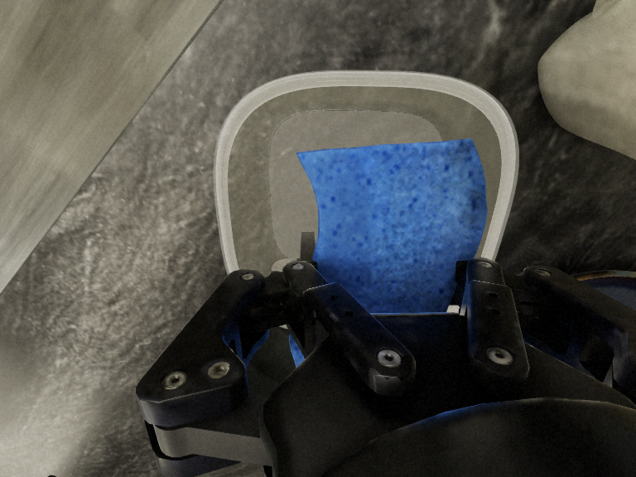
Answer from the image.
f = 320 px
Question: Would the spot at (15, 45) be more than 20 inches from the camera in this shot?
A. No B. Yes
Answer: B. Yes

Question: What's the distance to the spot at (21, 111) from the camera position?
A. 41.4 inches B. 68.0 inches C. 15.3 inches D. 25.2 inches
Answer: A. 41.4 inches

Question: Please report the distance between the lens and the spot at (45, 84).
A. 108.5 inches B. 65.8 inches C. 39.9 inches D. 24.2 inches
Answer: C. 39.9 inches

Question: depth from camera for the spot at (571, 141)
A. 19.2 inches B. 41.4 inches C. 89.2 inches D. 8.9 inches
Answer: D. 8.9 inches

Question: How far does the spot at (139, 83) lie from the point of view of this shot?
A. 22.4 inches B. 69.7 inches C. 39.6 inches
Answer: C. 39.6 inches

Question: Can you tell how far the spot at (440, 371) is from the camera?
A. 6.4 inches B. 3.1 inches
Answer: B. 3.1 inches

Question: Estimate the distance from the camera to the spot at (185, 290).
A. 11.5 inches B. 25.1 inches
Answer: A. 11.5 inches

Question: In three-dimensional space, how far apart are the spot at (45, 84) and the spot at (139, 83)?
A. 11.9 inches B. 17.1 inches C. 8.2 inches D. 24.6 inches
Answer: A. 11.9 inches

